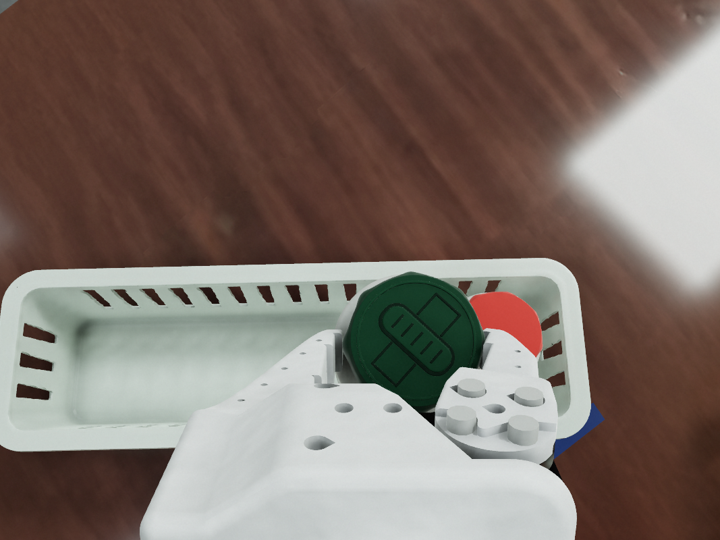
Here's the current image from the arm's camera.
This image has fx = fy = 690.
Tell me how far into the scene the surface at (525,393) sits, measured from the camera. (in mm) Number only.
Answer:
117
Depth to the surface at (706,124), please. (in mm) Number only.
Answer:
398
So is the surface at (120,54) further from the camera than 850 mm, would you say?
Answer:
no
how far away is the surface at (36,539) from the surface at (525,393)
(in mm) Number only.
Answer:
317
